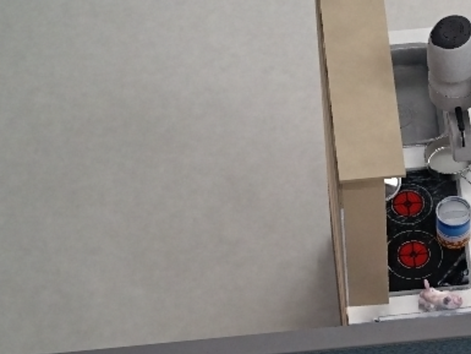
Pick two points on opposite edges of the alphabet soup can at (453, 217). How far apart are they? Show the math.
True size ≈ 9.9 cm
Edges: (453, 195), (453, 248)
Apparent size = 248 − 195 = 53 px
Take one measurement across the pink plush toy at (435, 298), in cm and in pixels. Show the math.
True size ≈ 7.5 cm
Edges: (420, 292), (457, 308)
Apparent size = √((457 − 420)² + (308 − 292)²) = 40 px
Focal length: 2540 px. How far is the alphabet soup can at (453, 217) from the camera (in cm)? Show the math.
Depth = focal length × true size / apparent size = 2540 × 9.9 / 53 = 474.5 cm
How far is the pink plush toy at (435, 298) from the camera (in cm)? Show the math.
Depth = focal length × true size / apparent size = 2540 × 7.5 / 40 = 476.2 cm
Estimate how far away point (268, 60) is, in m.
5.815
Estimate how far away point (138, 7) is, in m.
5.907
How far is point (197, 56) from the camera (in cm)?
582.5
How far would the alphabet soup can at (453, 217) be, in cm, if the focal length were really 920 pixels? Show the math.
Depth = focal length × true size / apparent size = 920 × 9.9 / 53 = 171.8 cm
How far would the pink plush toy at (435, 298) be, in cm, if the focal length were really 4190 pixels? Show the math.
Depth = focal length × true size / apparent size = 4190 × 7.5 / 40 = 785.6 cm
